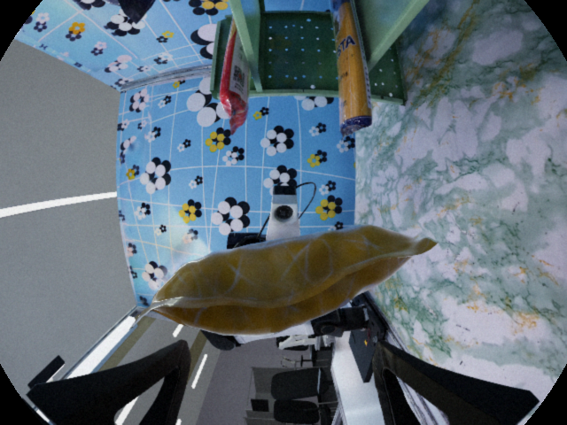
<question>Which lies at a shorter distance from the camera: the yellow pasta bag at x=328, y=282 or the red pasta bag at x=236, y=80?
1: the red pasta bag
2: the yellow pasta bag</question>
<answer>2</answer>
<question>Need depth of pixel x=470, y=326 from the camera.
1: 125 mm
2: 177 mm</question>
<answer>2</answer>
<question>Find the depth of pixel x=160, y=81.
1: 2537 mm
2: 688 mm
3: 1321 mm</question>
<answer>2</answer>
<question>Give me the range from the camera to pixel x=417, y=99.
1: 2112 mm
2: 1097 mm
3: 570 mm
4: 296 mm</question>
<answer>4</answer>
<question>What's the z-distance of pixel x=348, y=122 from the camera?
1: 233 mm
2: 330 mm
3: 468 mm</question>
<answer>1</answer>
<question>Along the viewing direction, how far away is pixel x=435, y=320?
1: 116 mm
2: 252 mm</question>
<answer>2</answer>
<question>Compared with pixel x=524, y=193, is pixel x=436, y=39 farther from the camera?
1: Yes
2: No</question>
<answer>1</answer>
